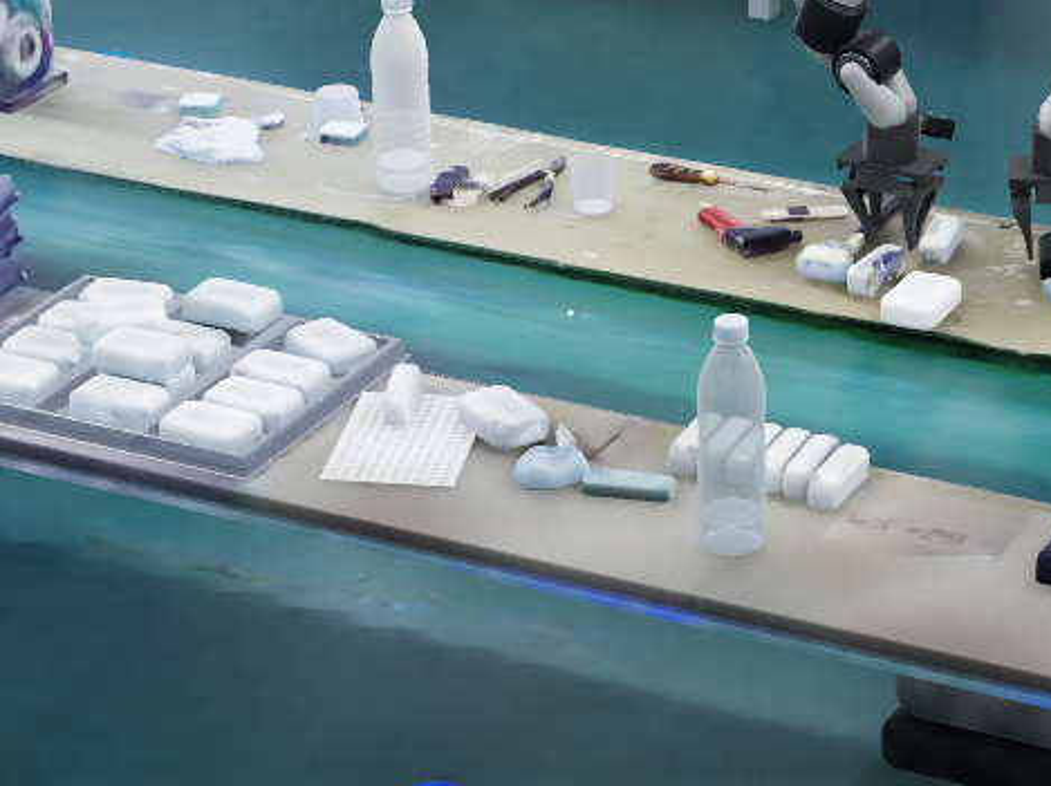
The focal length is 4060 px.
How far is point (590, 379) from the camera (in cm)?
404.7
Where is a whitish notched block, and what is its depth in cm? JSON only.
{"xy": [893, 258], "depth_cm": 422.2}
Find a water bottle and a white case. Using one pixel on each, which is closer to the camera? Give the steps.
Water bottle: pixel (738, 384), depth ~ 359.5 cm
White case: pixel (211, 307), depth ~ 404.3 cm
Compare the depths: 359.5 < 404.3
Closer to the camera: water bottle
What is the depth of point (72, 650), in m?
5.006
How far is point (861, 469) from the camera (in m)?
3.798
